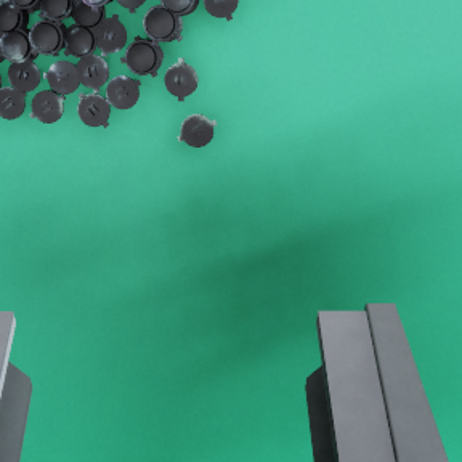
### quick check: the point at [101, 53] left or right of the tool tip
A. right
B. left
B

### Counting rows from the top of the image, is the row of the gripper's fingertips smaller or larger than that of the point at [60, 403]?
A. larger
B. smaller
B

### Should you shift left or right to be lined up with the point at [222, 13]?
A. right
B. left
A

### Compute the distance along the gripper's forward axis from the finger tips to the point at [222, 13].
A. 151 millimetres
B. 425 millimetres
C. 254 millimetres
A

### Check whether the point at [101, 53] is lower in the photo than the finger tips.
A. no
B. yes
A

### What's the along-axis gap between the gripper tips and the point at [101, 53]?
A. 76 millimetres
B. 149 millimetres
B

